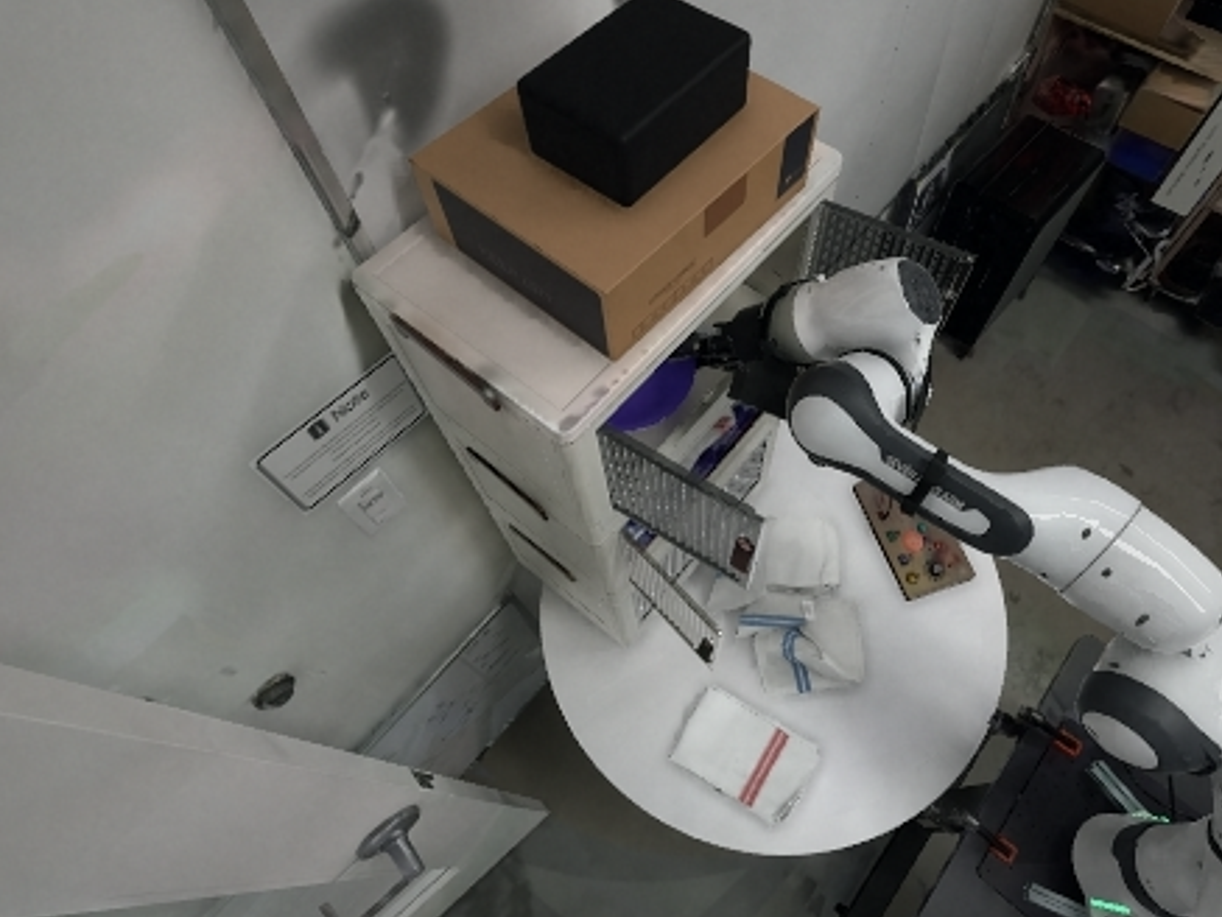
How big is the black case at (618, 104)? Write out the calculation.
Actual size: about 19.8 cm
Edges: (550, 164), (719, 17)
Size in the image = sqrt((719 - 550)^2 + (164 - 17)^2) = 224 px
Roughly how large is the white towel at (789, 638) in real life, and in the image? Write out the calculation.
Actual size: about 21.5 cm
Edges: (752, 643), (860, 629)
Size in the image = sqrt((860 - 752)^2 + (643 - 629)^2) = 109 px
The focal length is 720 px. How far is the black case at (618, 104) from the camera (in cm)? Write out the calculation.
Distance from the camera = focal length * actual size / size in the image = 720 * 19.8 / 224 = 63.6 cm
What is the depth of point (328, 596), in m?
1.07
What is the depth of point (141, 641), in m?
0.83
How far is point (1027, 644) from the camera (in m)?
2.13
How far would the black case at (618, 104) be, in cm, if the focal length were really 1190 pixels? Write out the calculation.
Distance from the camera = focal length * actual size / size in the image = 1190 * 19.8 / 224 = 105.2 cm
